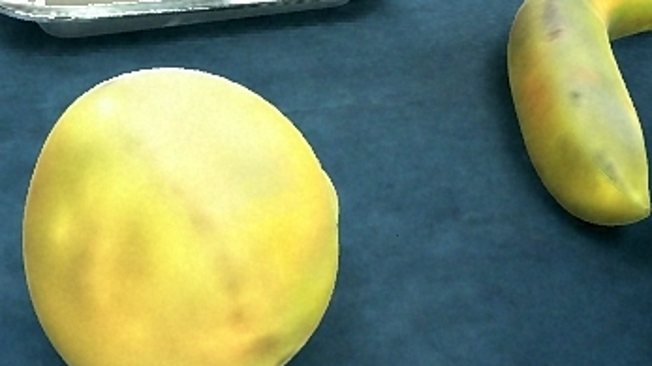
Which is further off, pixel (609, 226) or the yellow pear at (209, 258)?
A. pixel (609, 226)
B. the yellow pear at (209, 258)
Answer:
A
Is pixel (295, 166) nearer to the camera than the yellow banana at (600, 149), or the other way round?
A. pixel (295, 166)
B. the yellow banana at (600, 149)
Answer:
A
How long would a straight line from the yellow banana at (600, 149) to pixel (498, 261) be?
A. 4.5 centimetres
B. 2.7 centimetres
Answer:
A
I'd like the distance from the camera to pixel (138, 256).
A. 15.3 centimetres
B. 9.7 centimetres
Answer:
A
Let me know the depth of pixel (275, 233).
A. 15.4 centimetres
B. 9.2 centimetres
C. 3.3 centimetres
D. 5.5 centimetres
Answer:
A
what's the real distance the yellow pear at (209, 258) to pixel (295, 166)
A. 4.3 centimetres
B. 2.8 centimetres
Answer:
B
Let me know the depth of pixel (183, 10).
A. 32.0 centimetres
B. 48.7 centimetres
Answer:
A
